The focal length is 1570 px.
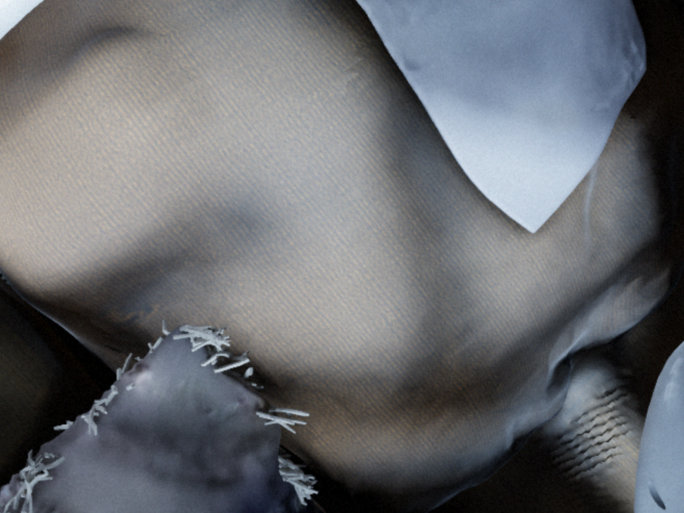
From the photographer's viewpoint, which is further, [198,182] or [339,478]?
[339,478]

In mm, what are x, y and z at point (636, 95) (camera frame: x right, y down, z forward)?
(224, -123, 1192)

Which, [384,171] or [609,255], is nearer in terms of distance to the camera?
[384,171]

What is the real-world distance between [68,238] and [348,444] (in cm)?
26.1

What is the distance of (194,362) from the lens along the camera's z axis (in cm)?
102.1

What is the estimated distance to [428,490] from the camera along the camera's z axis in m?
1.220

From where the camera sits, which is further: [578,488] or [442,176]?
[578,488]

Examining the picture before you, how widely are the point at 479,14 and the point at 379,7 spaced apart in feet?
0.232

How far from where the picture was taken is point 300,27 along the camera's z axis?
42.69 inches

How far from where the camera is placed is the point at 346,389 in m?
1.131

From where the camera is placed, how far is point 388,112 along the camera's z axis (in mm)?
1085

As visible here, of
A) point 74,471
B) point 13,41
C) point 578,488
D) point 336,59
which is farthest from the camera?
point 578,488

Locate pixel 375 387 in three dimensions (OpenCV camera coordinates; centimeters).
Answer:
(2.4, 9.5, 113.7)

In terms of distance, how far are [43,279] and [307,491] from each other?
23.1cm

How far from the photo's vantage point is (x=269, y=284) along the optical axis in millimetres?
1091

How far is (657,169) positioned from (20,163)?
48.7 cm

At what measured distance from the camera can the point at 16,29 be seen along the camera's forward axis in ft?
3.849

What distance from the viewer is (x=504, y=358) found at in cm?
118.7

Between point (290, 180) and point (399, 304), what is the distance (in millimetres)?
123

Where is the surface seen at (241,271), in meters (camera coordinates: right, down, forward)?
(-0.069, 0.010, 1.081)

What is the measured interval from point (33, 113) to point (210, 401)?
9.03 inches

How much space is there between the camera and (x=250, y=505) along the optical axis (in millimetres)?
1056

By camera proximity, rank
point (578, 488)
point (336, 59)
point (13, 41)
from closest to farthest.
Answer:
point (336, 59)
point (13, 41)
point (578, 488)
